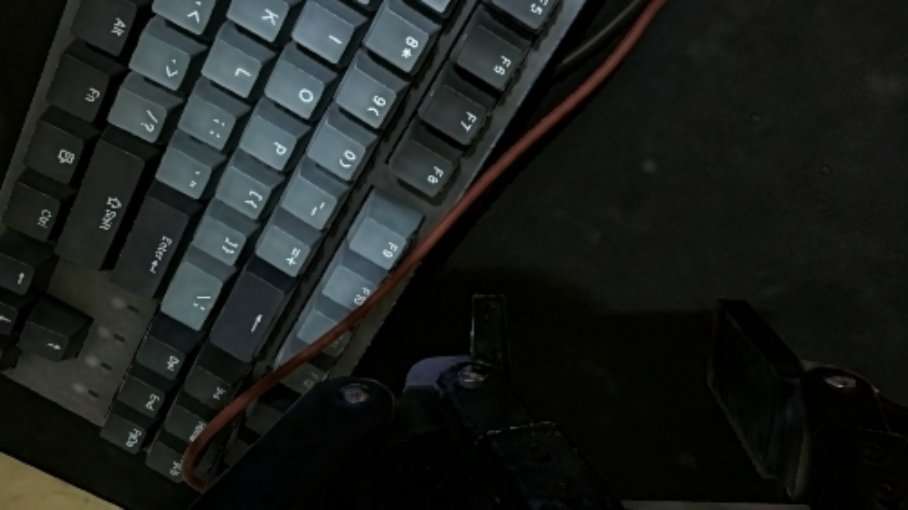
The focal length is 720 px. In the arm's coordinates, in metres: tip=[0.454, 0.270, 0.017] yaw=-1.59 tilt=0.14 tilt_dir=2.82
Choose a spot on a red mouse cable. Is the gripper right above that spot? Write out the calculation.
Red mouse cable: at (559, 113)
Spot straight below the gripper: (577, 187)
Error right in the picture ≈ -0.010 m
Error up in the picture ≈ 0.031 m
Picture right, in the arm's axes = (cos(yaw), sin(yaw)) = (cos(-1.59), sin(-1.59)) = (-0.019, -1.000)
Picture up, in the arm's axes = (-sin(yaw), cos(yaw)) = (1.000, -0.019)
Move = error right · picture right + error up · picture up = -0.010 · (-0.019, -1.000) + 0.031 · (1.000, -0.019) = (0.031, 0.009) m
New position = tip + move = (0.454, 0.270) + (0.031, 0.009) = (0.485, 0.279) m
Length of the move = √(0.031² + 0.009²) = 0.032 m
Lined up (within 0.02 m)? 0.032 ≥ 0.02, so no
